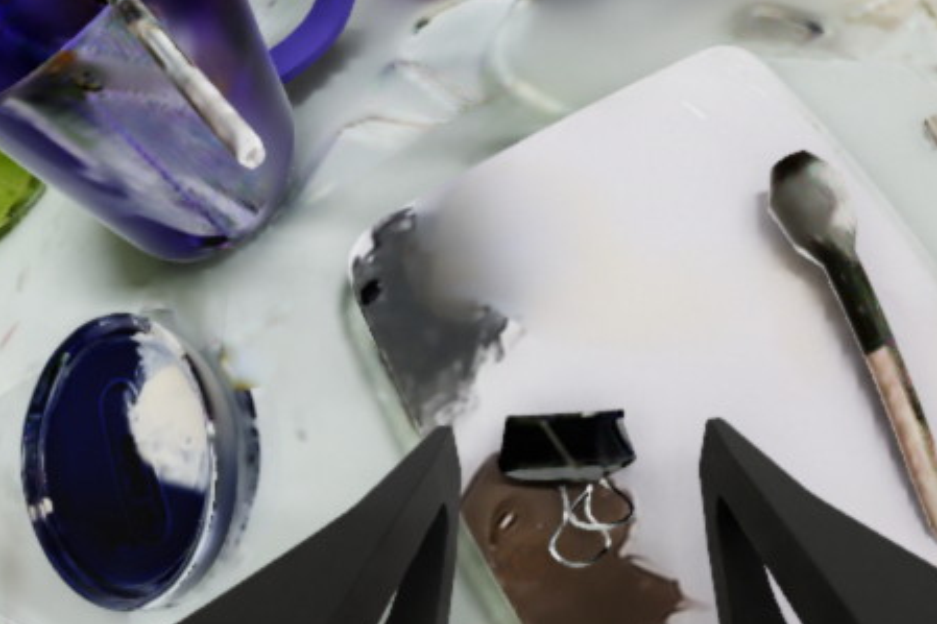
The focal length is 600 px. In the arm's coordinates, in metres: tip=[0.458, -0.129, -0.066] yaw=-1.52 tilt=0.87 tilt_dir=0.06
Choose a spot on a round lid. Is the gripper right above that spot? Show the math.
Round lid: at (161, 445)
Where the gripper would land: (579, 452)
Offset right in the image: about -0.118 m
Offset up in the image: about -0.001 m
Image right, in the arm's axes = (cos(yaw), sin(yaw)) = (cos(-1.52), sin(-1.52)) = (0.051, -0.999)
Image up, in the arm's axes = (-sin(yaw), cos(yaw)) = (0.999, 0.051)
Move = offset right * image right + offset up * image up = -0.118 * (0.051, -0.999) + (-0.001) * (0.999, 0.051) = (-0.007, 0.118) m
New position = tip + move = (0.458, -0.129) + (-0.007, 0.118) = (0.451, -0.011) m
Distance to move = sqrt((-0.007)^2 + 0.118^2) = 0.118 m
Lined up (within 0.02 m)? 0.118 >= 0.02, so no
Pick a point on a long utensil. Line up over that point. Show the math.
Long utensil: at (800, 205)
Where the gripper would land: (579, 452)
Offset right in the image: about 0.055 m
Offset up in the image: about 0.054 m
Image right, in the arm's axes = (cos(yaw), sin(yaw)) = (cos(-1.52), sin(-1.52)) = (0.051, -0.999)
Image up, in the arm's axes = (-sin(yaw), cos(yaw)) = (0.999, 0.051)
Move = offset right * image right + offset up * image up = 0.055 * (0.051, -0.999) + 0.054 * (0.999, 0.051) = (0.057, -0.052) m
New position = tip + move = (0.458, -0.129) + (0.057, -0.052) = (0.515, -0.181) m
Distance to move = sqrt(0.057^2 + (-0.052)^2) = 0.077 m
Already lined up (within 0.02 m)? 0.077 >= 0.02, so no
